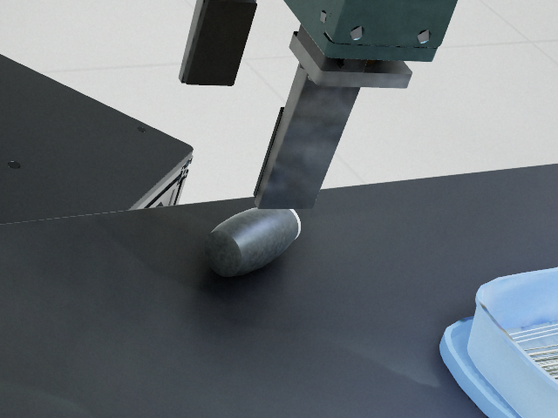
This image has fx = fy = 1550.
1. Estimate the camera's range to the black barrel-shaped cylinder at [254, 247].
About 27.1 inches.
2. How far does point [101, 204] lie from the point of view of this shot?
Maybe 60.0 inches.
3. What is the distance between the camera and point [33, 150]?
It's 61.7 inches away.
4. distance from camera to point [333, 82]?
21.2 inches from the camera.
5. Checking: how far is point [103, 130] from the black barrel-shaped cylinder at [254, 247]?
Close to 38.1 inches.
